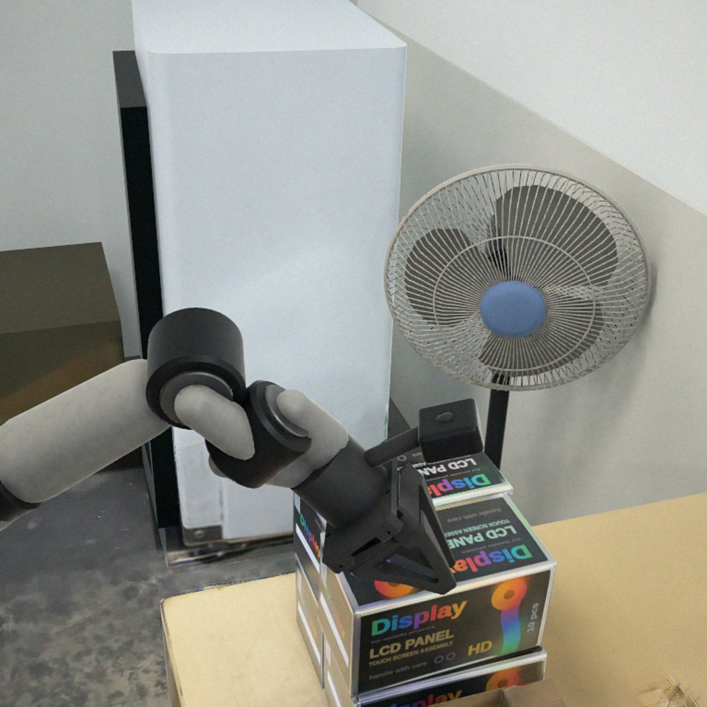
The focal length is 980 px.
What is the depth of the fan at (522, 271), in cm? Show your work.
Real size ~ 40.0 cm
Edges: (430, 363), (604, 191)
Size in the image = sqrt((604 - 430)**2 + (363 - 191)**2) = 245 px
Distance = focal length * real size / size in the image = 980 * 40.0 / 245 = 160.0 cm
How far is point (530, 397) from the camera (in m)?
2.036
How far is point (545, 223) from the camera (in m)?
1.529
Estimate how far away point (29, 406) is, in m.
2.415
